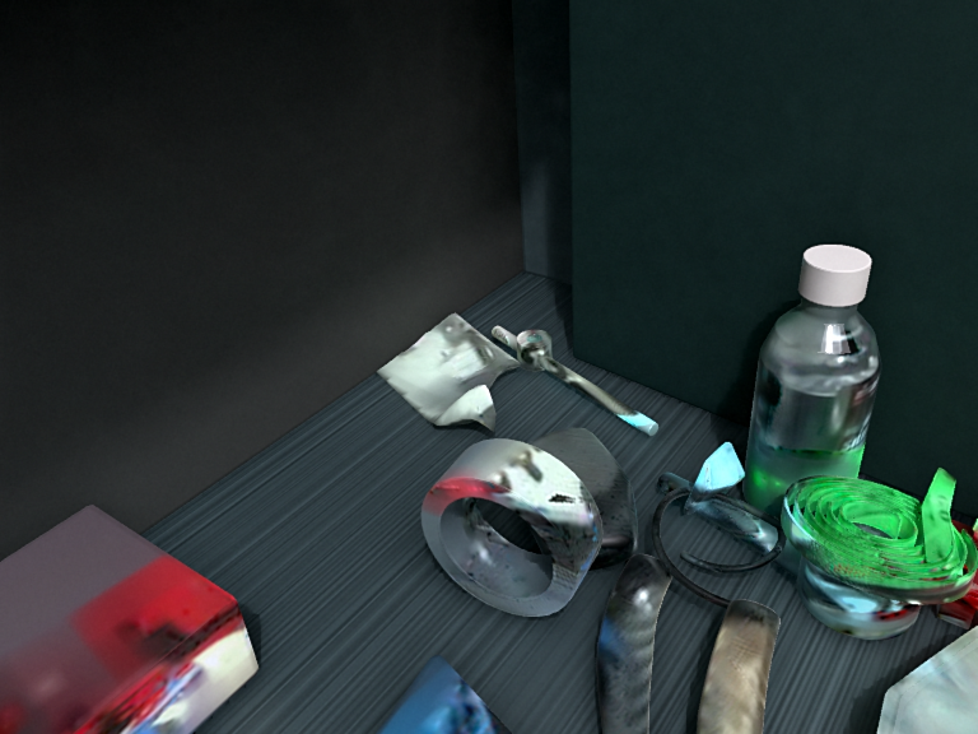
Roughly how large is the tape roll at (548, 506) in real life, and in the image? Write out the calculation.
Actual size ≈ 6.8 cm
Edges: (444, 474), (583, 578)
Apparent size = √((583 - 444)² + (578 - 474)²) = 174 px
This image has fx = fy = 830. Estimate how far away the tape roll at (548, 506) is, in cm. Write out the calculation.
Distance = focal length · actual size / apparent size = 830 · 6.8 / 174 = 32.4 cm
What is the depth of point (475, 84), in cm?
52.6
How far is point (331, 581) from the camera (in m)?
0.378
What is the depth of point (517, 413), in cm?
48.0
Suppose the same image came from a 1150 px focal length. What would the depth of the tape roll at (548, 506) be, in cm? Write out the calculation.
Distance = focal length · actual size / apparent size = 1150 · 6.8 / 174 = 44.9 cm
